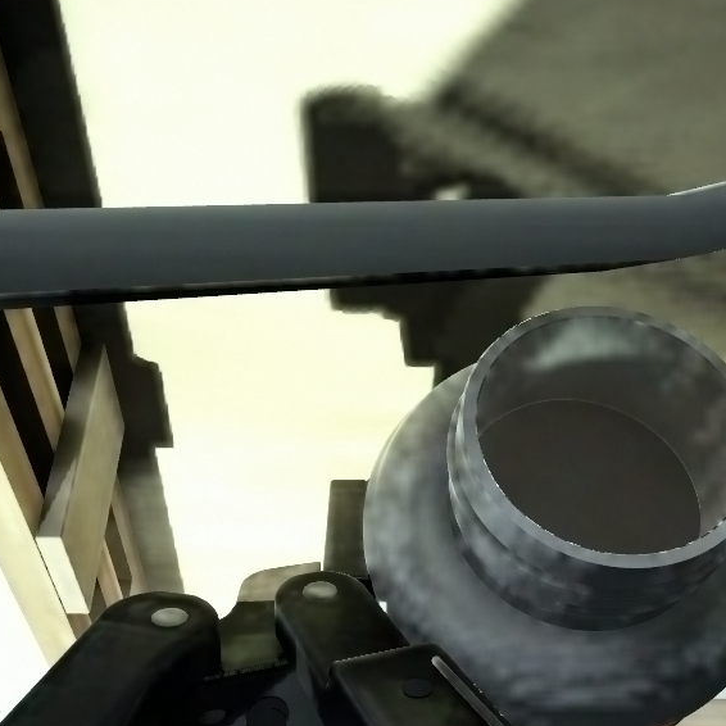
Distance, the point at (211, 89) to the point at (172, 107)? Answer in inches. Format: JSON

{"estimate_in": 0.3}

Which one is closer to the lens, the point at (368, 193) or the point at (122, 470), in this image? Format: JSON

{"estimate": "point at (368, 193)"}

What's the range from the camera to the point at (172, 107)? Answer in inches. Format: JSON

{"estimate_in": 6.5}

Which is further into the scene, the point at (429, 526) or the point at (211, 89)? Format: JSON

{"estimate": "point at (211, 89)"}

